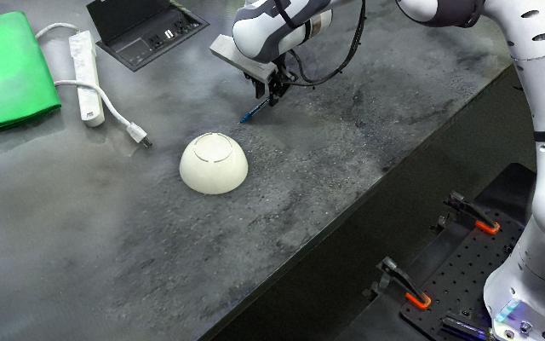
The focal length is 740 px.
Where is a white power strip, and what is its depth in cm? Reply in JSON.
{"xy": [86, 97], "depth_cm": 149.9}
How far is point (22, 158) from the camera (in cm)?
142.9
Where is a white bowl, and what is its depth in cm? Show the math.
Pixel: (222, 170)
Edge pixels: (179, 163), (247, 163)
Size in pixels = 247 − 179 = 68 px
True size ≈ 12.9 cm
Distance from the camera = focal length × true size / size in pixels = 740 × 12.9 / 68 = 140.4 cm
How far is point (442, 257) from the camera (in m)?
1.329
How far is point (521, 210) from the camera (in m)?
1.404
